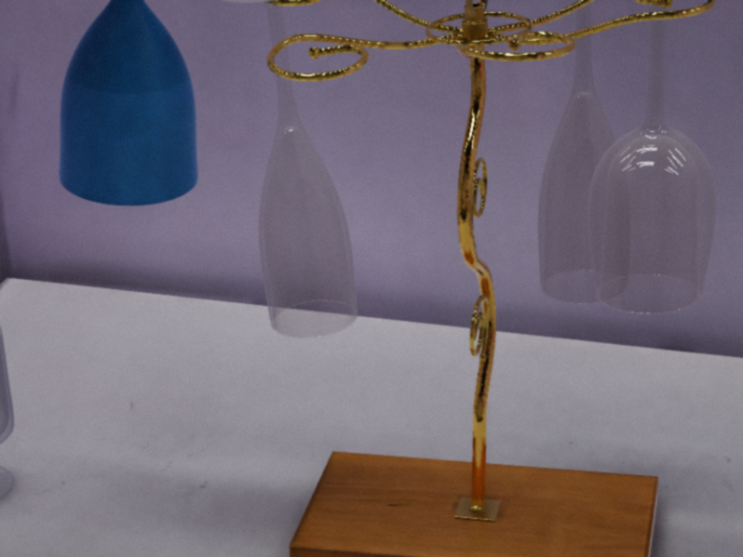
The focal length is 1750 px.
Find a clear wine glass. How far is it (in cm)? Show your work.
Location: (657, 167)
Opposite edges: (597, 166), (710, 166)
Size in the image = 710 - 597 = 113 px
Physical size ≈ 6.0 cm
Depth = focal length · physical size / size in the image = 1750 · 6.0 / 113 = 92.9 cm
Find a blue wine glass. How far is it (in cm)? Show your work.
Location: (113, 79)
Opposite edges: (60, 102), (195, 102)
Size in the image = 195 - 60 = 135 px
Physical size ≈ 7.7 cm
Depth = focal length · physical size / size in the image = 1750 · 7.7 / 135 = 99.8 cm
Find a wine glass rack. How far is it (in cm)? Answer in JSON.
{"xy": [564, 547], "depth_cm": 104.6}
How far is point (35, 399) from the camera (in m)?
1.30
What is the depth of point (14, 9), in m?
1.38
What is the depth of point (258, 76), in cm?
133.4
